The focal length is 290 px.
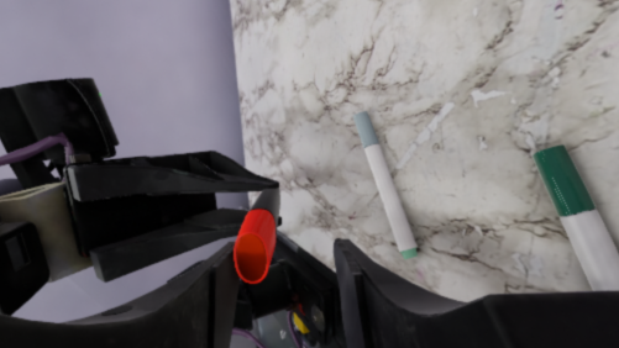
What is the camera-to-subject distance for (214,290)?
0.331 ft

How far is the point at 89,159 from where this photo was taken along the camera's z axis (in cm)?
18.7

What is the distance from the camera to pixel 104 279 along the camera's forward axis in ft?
0.58

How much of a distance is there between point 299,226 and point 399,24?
0.879 feet

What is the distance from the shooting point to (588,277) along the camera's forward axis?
11.7 centimetres

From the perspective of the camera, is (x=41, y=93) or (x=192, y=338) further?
(x=41, y=93)

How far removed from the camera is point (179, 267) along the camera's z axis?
60.6cm

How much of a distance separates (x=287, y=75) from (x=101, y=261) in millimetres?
288

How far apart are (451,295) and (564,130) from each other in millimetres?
119

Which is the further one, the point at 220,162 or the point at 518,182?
the point at 220,162

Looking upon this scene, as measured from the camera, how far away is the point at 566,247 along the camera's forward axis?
132 mm

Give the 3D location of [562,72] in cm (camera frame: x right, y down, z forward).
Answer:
(11.2, -4.3, 13.1)

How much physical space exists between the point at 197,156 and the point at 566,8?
0.23 m

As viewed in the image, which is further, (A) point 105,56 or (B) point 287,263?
(A) point 105,56

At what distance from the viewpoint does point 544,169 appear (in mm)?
128

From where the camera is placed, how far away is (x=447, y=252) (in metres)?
0.19

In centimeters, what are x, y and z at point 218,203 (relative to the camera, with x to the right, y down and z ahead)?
(-20.1, 7.0, 63.0)
